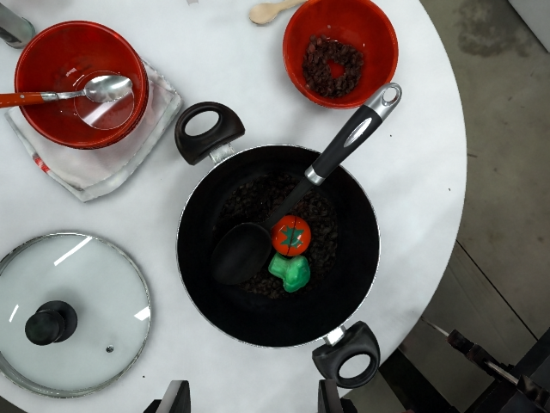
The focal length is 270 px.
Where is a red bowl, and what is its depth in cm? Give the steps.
Location: (339, 19)
Edge pixels: (282, 54), (398, 54)
Size in the image = 398 − 282 = 116 px
True size ≈ 16.1 cm
Distance from the camera = focal length × true size ÷ size in the image = 270 × 16.1 ÷ 116 = 37.5 cm
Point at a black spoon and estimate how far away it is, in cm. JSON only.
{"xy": [257, 242], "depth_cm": 40.4}
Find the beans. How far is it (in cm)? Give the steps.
Location: (319, 255)
Edge pixels: (319, 274), (323, 248)
Size in the image = √((323 − 319)² + (274 − 248)²) = 26 px
True size ≈ 4.1 cm
Distance from the camera = focal length × true size ÷ size in the image = 270 × 4.1 ÷ 26 = 42.6 cm
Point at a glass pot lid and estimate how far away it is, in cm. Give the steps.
Location: (73, 308)
Edge pixels: (76, 232), (76, 397)
Size in the image = 397 − 232 = 165 px
True size ≈ 24.4 cm
Distance from the camera = focal length × true size ÷ size in the image = 270 × 24.4 ÷ 165 = 39.9 cm
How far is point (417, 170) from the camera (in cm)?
43.5
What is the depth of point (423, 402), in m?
0.447
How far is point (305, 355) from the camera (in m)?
0.428
